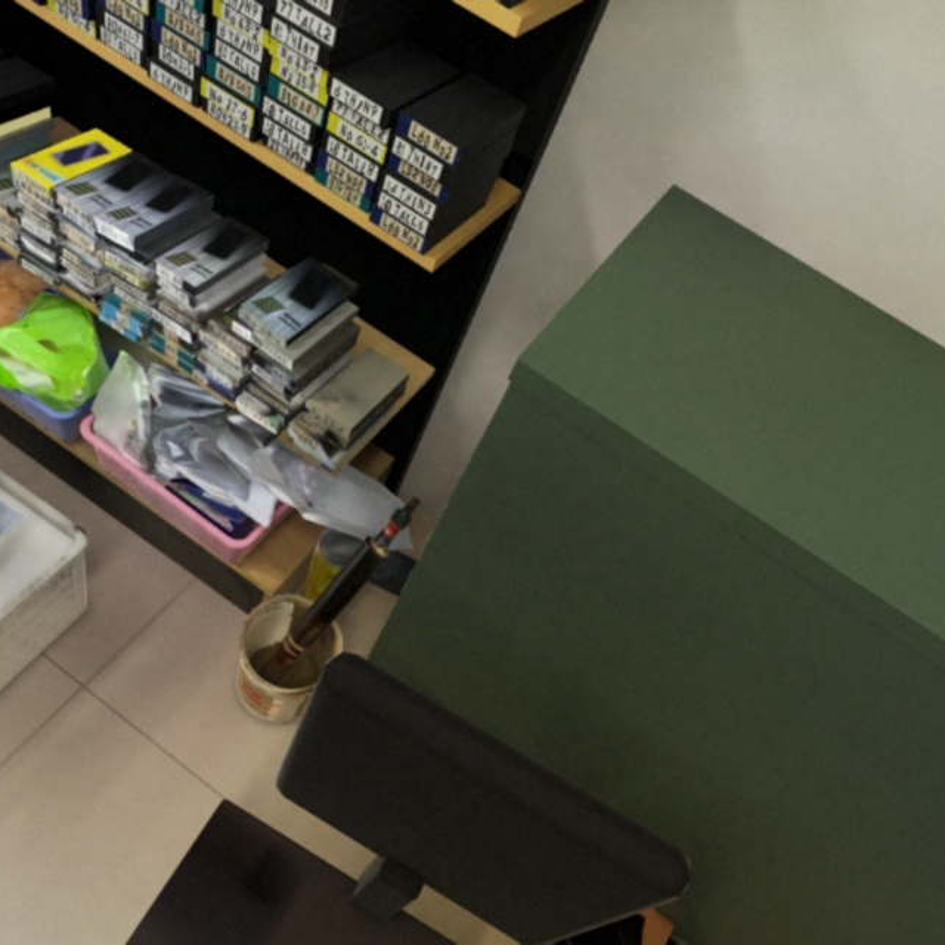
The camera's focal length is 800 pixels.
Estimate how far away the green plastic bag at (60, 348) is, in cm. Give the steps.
True span ≈ 18.9 cm
Opposite edges: (8, 388), (94, 323)
Span in pixels = sqrt((94 - 8)^2 + (388 - 323)^2) = 108 px
Distance = focal length * true span / span in pixels = 800 * 18.9 / 108 = 140.0 cm
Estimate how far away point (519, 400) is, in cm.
82.4
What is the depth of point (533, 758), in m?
1.25
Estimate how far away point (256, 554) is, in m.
1.50
